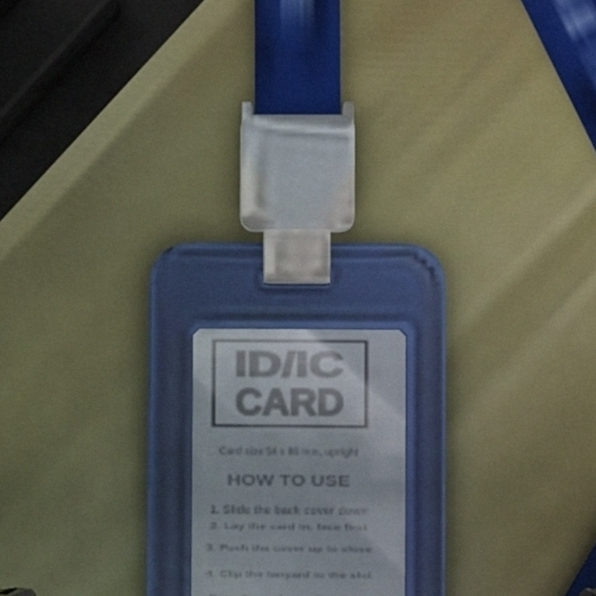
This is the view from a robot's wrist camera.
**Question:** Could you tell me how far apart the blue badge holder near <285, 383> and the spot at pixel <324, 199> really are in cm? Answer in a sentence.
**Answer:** It's about 4.3 centimetres.

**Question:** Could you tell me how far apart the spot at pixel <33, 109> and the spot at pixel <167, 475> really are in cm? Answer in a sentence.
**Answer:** It's about 50.3 centimetres.

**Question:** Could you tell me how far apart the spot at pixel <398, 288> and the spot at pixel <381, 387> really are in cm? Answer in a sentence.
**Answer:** It's about 2.3 centimetres.

